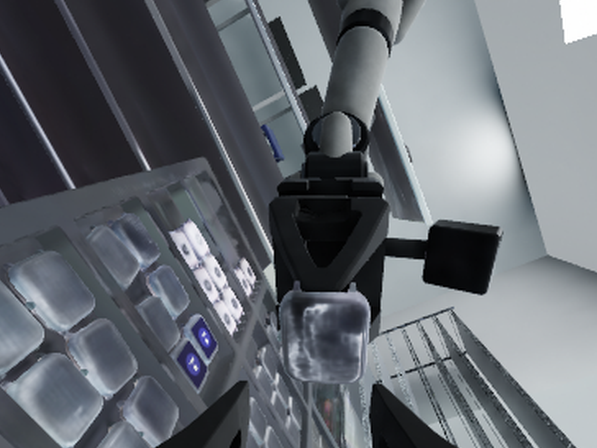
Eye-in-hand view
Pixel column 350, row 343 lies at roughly 13.2 centimetres from the camera.
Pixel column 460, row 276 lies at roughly 21.5 centimetres from the camera.
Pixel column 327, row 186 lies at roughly 21.7 centimetres from the camera.
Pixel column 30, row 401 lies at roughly 15.5 centimetres from the camera.
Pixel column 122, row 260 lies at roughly 26.6 centimetres from the camera.
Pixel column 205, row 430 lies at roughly 6.6 centimetres from the camera.
